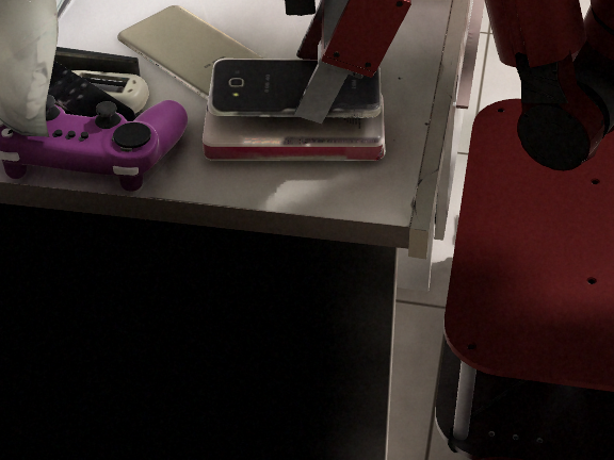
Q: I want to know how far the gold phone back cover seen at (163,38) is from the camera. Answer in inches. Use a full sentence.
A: The camera is separated from the gold phone back cover seen at (163,38) by 46.9 in.
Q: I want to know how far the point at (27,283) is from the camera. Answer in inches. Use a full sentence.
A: The camera is separated from the point at (27,283) by 45.2 in.
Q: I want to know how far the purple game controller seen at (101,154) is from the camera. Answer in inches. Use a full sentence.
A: The camera is separated from the purple game controller seen at (101,154) by 39.9 in.
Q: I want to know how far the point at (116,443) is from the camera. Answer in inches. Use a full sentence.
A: The camera is separated from the point at (116,443) by 51.3 in.
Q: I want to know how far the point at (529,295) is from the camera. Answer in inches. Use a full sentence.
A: The camera is separated from the point at (529,295) by 63.0 in.
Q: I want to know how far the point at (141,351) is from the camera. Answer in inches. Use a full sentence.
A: The camera is separated from the point at (141,351) by 46.8 in.
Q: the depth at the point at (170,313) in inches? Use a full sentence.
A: The point at (170,313) appears at a camera distance of 44.9 in.
